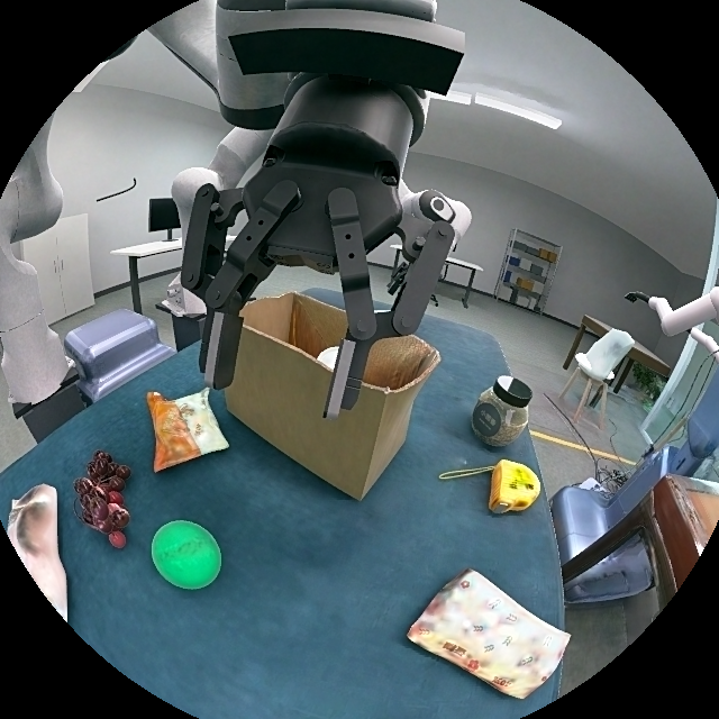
The camera sees the green ball near <199, 566> at a depth of 0.138 meters.
The camera's distance to the yellow tape measure near <517, 480> is greater than its distance to the cream patterned packet near <472, 602> by 0.132 meters.
In camera coordinates, the orange snack packet near <194, 416> has a depth of 0.310 meters.
The glass grain jar near <501, 416> lies at roughly 0.356 meters from the camera.
In this image, the depth of the dark red grapes near <99, 495> is roughly 0.143 meters.
